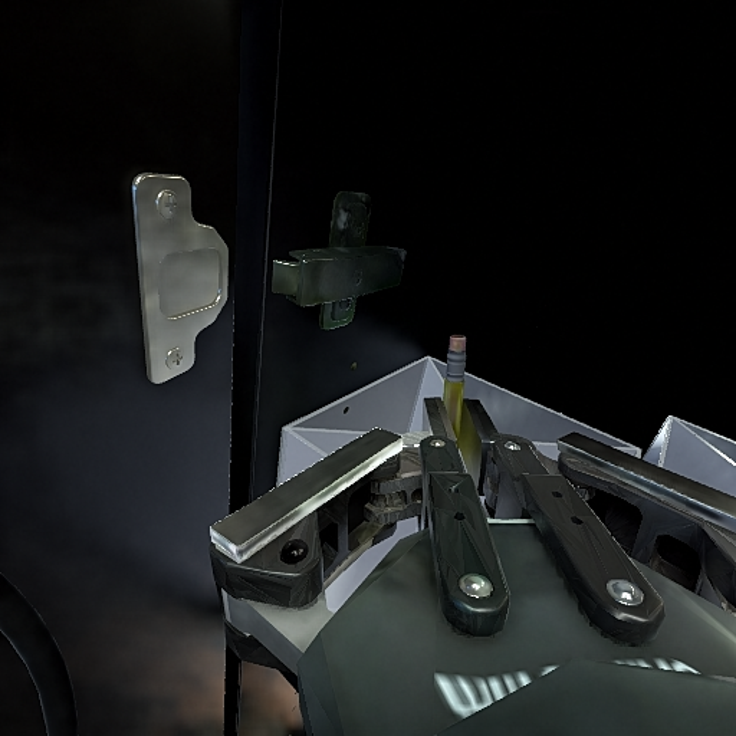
Q: Pick the nearer of the point at (94, 718) and the point at (260, 499).
A: The point at (260, 499)
Q: What depth does the camera see the point at (15, 493) at, in centimetres?
A: ~9.6 centimeters
Q: Tell me the distance from the viewpoint to the point at (122, 729). Answer in centimetres.
A: ~17.1 centimeters
